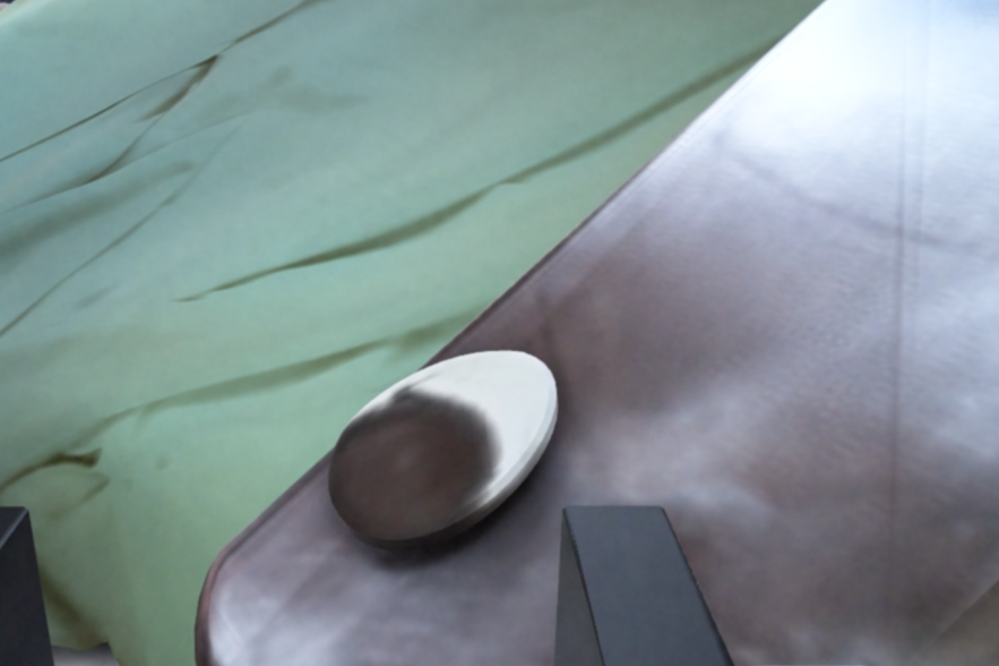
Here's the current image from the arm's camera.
- Hey, is the hand aimed at the spot at pixel x=511, y=411 to within about 10 mm?
- no
- How much left-right adjustment before the fingers are lined up with the brown white oval disc? Measure in mm.
- right: 12 mm
- Distance the end effector must still advance to draw level with the brown white oval disc? Measure in mm.
- 60 mm
- tcp to the spot at pixel x=511, y=411 along the approach axis, how far
Measure in mm.
- 64 mm
